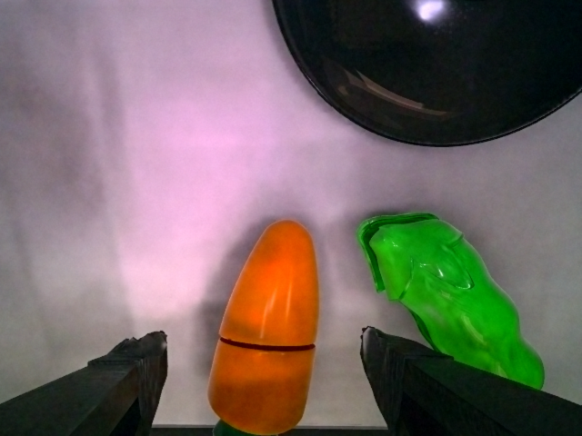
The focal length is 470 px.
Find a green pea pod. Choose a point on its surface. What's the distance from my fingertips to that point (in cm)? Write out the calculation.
Where the fingertips would meet: pixel (264, 338), depth ~ 14.6 cm
Green pea pod: pixel (468, 302), depth ~ 14.3 cm
Forward = object depth - fingertip depth = 14.3 - 14.6 = -0.3 cm
Right of the fingertips ~ 6.2 cm
Down from the fingertips ~ -1.2 cm
Distance = sqrt(forward**2 + right**2 + down**2) = sqrt((-0.3)**2 + 6.2**2 + (-1.2)**2) = 6.3 cm
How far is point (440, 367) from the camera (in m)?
0.107
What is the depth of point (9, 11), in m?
0.141
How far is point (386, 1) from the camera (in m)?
0.131
